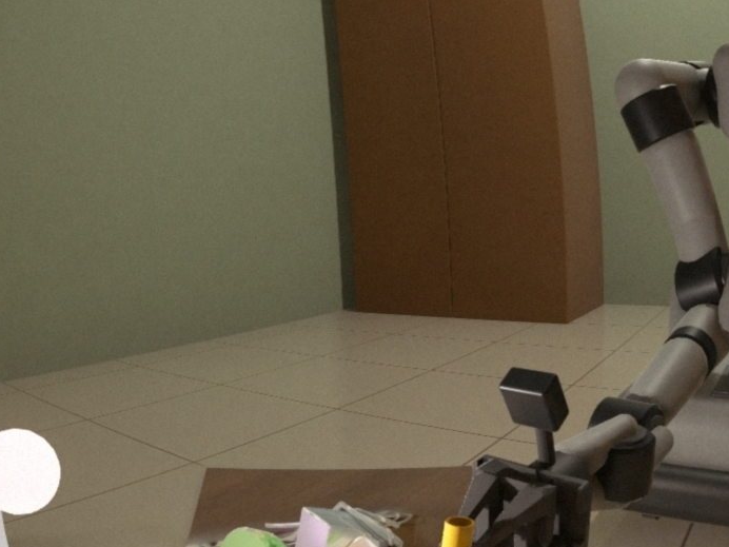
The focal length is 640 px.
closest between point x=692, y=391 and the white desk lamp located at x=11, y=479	The white desk lamp located at x=11, y=479.
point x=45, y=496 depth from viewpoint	16.7 inches.
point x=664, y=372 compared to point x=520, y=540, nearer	Point x=520, y=540.
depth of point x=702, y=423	27.0 inches.
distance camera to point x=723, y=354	25.7 inches.
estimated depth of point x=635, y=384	23.6 inches.
